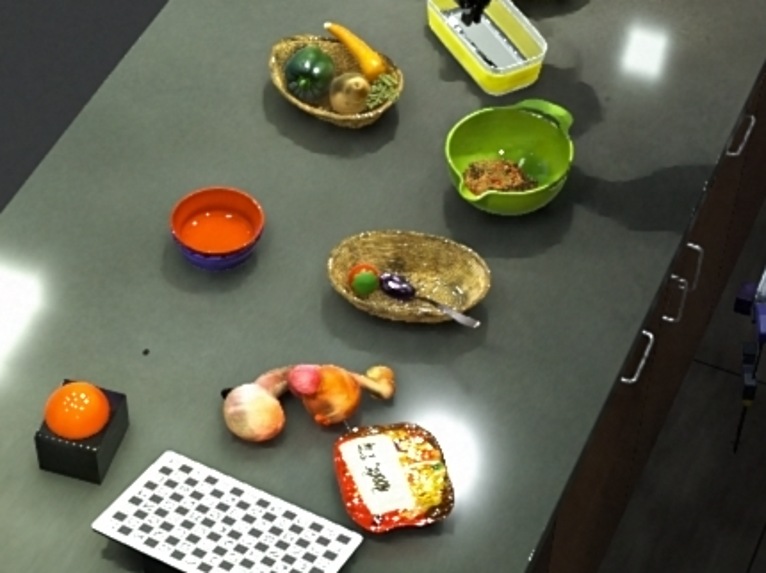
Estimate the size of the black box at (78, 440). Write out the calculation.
Physical size ≈ 13.5 cm
Edge pixels: (68, 476), (94, 386)
Size in the image = √((94 - 68)² + (476 - 386)²) = 94 px
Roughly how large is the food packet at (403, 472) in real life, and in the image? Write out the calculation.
Physical size ≈ 14.8 cm
Edge pixels: (340, 484), (448, 465)
Size in the image = √((448 - 340)² + (484 - 465)²) = 110 px
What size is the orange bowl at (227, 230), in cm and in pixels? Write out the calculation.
Physical size ≈ 13.9 cm
Edge pixels: (171, 222), (263, 222)
Size in the image = 263 - 171 = 92 px
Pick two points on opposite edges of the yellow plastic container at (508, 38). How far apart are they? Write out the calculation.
Physical size ≈ 12.8 cm
Edge pixels: (455, 56), (514, 5)
Size in the image = √((514 - 455)² + (56 - 5)²) = 78 px
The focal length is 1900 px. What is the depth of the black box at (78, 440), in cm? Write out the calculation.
Distance from the camera = focal length × physical size / size in the image = 1900 × 13.5 / 94 = 272.9 cm
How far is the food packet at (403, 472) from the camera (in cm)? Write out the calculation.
Distance from the camera = focal length × physical size / size in the image = 1900 × 14.8 / 110 = 255.6 cm
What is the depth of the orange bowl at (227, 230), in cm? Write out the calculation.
Distance from the camera = focal length × physical size / size in the image = 1900 × 13.9 / 92 = 287.1 cm
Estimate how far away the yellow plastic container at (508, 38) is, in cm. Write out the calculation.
Distance from the camera = focal length × physical size / size in the image = 1900 × 12.8 / 78 = 311.8 cm
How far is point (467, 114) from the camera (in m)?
3.043
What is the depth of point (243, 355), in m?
2.749
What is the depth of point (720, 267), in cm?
363.2
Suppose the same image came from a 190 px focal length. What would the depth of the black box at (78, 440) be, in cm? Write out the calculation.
Distance from the camera = focal length × physical size / size in the image = 190 × 13.5 / 94 = 27.3 cm
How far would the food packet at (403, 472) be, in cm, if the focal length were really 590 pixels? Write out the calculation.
Distance from the camera = focal length × physical size / size in the image = 590 × 14.8 / 110 = 79.4 cm
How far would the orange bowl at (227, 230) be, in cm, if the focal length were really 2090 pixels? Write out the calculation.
Distance from the camera = focal length × physical size / size in the image = 2090 × 13.9 / 92 = 315.8 cm
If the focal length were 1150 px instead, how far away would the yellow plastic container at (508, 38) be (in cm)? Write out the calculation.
Distance from the camera = focal length × physical size / size in the image = 1150 × 12.8 / 78 = 188.7 cm
